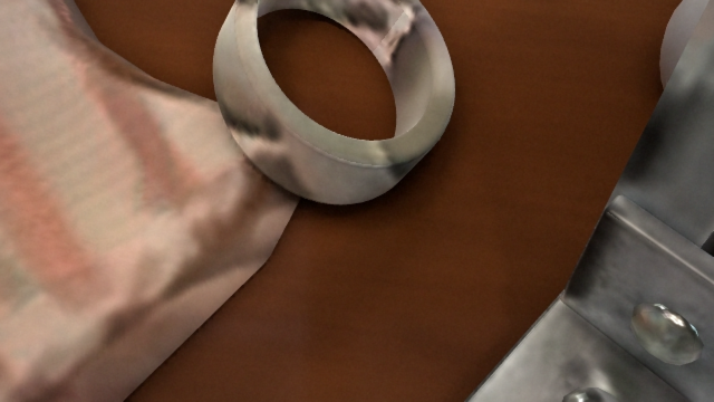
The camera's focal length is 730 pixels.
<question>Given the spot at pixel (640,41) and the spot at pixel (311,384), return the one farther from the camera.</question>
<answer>The spot at pixel (640,41).</answer>
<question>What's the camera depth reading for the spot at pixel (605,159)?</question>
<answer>Approx. 21.7cm.</answer>
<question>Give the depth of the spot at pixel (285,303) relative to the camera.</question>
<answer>Approx. 19.4cm.</answer>
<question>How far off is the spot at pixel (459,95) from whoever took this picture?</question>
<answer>Approx. 23.3cm.</answer>
